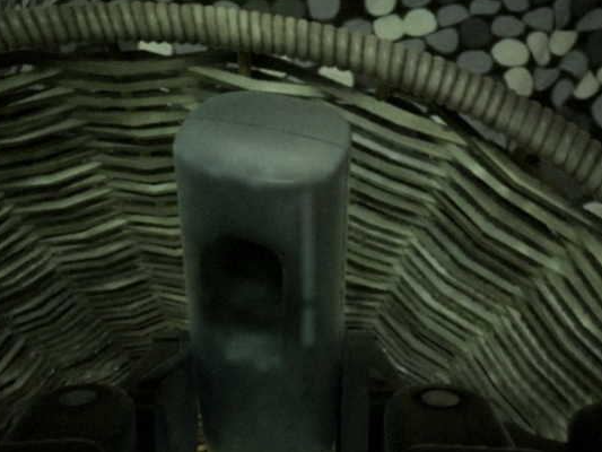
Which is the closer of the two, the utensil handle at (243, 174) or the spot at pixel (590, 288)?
The utensil handle at (243, 174)
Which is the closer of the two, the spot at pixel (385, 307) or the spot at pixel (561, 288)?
The spot at pixel (561, 288)
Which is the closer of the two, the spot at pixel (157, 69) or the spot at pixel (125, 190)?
The spot at pixel (157, 69)
